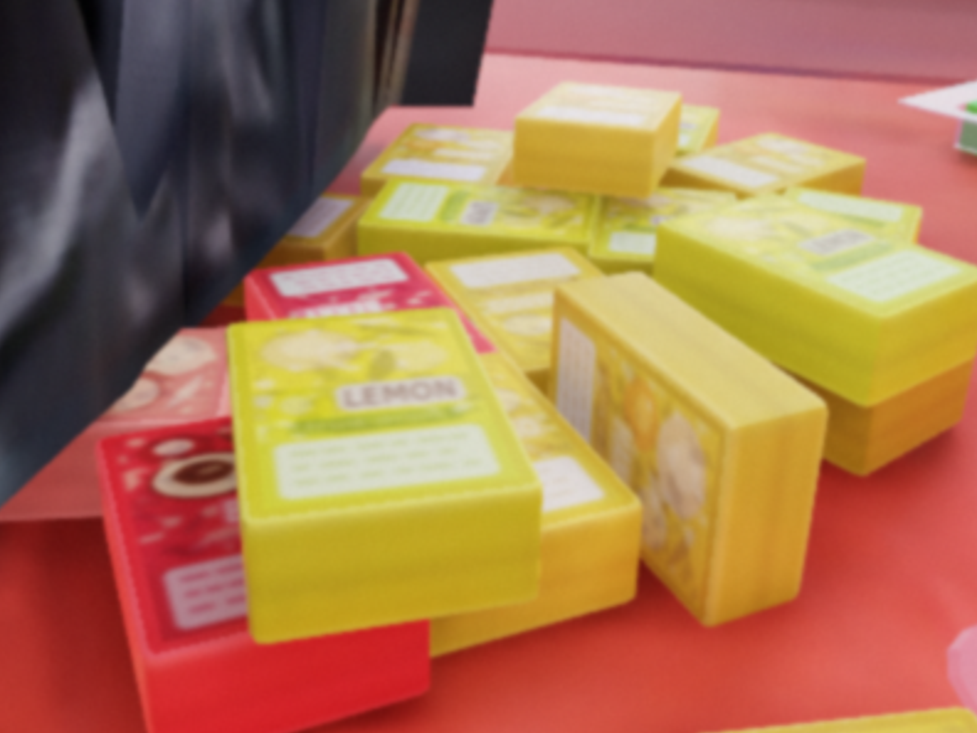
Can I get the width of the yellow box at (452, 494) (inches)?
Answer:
About 0.6in, judging by the image.
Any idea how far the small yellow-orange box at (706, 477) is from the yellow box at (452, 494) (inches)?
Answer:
It's about 0.8in.
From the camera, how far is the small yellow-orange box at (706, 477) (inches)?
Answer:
I'd say 3.0in.
